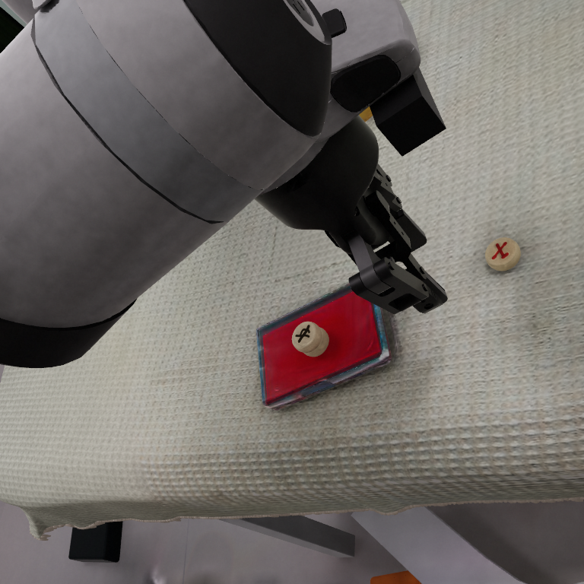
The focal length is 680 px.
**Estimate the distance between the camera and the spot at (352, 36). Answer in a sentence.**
In camera coordinates, the spot at (352, 36) has a depth of 31.4 cm.

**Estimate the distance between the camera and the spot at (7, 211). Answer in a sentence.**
In camera coordinates, the spot at (7, 211) has a depth of 21.4 cm.

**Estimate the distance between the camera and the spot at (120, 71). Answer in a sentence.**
In camera coordinates, the spot at (120, 71) has a depth of 19.7 cm.

